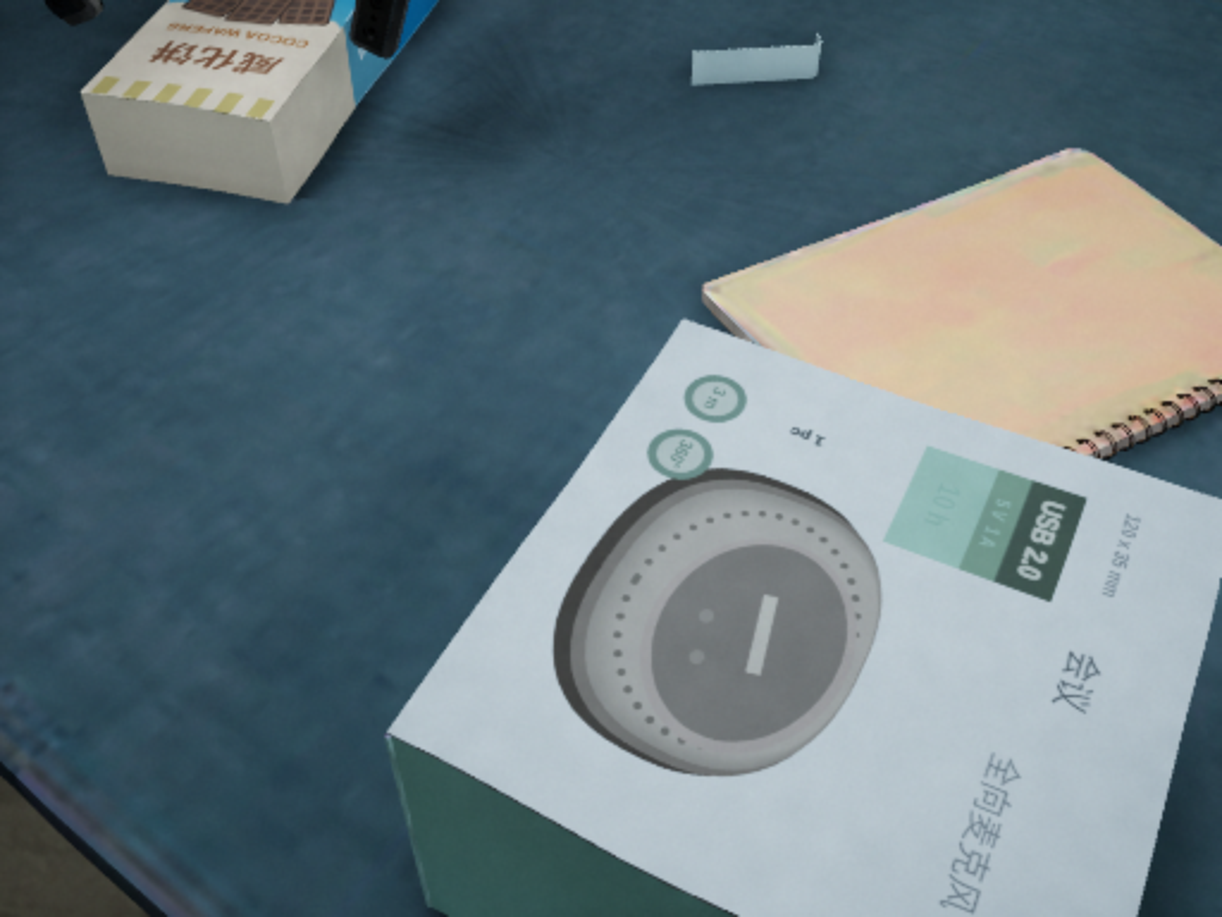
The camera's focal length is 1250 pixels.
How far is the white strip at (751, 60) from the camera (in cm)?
65.5
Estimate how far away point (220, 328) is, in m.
0.524
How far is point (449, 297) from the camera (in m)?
0.537
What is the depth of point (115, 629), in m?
0.422
